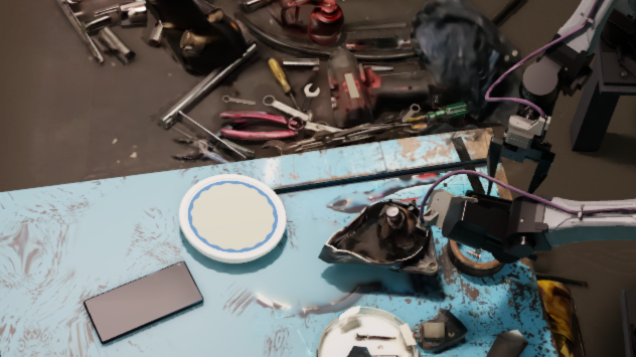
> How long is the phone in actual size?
Somewhere around 0.6 ft.
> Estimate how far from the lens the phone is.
I'd say 12.0 ft.
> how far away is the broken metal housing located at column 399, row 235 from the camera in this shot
12.1 ft.
